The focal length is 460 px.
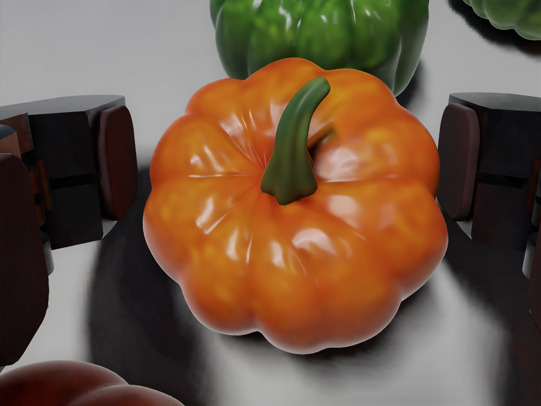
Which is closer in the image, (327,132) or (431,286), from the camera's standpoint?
(327,132)

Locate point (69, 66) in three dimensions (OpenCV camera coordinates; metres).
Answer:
(-0.092, -0.062, 0.209)

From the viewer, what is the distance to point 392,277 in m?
0.10

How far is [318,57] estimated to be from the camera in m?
0.14

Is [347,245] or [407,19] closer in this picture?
[347,245]

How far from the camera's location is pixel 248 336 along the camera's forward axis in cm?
14.7

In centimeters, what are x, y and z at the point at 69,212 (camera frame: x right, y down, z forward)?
(-4.9, 0.2, 11.2)

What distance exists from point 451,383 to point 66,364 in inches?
4.28

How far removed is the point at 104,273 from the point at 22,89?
101 mm

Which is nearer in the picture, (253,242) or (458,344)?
(253,242)

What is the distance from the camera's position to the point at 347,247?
0.322 ft

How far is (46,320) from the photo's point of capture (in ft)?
0.49

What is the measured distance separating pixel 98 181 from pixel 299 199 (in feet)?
0.17

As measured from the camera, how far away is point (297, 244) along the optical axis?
99 millimetres

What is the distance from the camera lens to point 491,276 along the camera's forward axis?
0.16 metres

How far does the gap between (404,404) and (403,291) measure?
4.8 centimetres

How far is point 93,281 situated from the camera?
15.7cm
